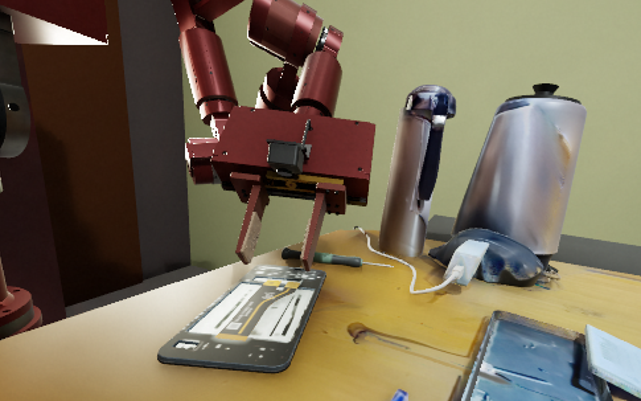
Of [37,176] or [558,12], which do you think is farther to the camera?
[558,12]

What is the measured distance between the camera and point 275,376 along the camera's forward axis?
164mm

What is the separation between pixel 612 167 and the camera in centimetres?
125.5

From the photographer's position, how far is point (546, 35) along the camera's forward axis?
1.387 meters

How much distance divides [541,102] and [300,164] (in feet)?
0.973

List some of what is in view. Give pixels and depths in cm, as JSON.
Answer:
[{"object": "phone back cover", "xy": [550, 396], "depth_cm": 13.8}, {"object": "steel electric kettle", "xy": [537, 197], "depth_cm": 33.1}]

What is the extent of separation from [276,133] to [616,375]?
0.322 metres

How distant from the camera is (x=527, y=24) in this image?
4.671 ft

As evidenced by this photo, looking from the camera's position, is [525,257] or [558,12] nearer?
[525,257]

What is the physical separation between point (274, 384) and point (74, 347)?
120 millimetres

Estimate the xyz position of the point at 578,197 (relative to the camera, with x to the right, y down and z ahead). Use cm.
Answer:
(131.5, -1.4, 132.3)

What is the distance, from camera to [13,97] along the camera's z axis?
39.1cm

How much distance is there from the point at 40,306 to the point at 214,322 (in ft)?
2.650

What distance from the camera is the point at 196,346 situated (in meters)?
0.185

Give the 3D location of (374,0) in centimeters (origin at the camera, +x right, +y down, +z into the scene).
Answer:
(33.2, -103.2, 177.1)

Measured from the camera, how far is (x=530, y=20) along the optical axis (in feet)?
4.653

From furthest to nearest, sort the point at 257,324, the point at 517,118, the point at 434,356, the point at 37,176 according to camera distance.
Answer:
1. the point at 37,176
2. the point at 517,118
3. the point at 257,324
4. the point at 434,356

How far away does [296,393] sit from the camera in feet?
0.492
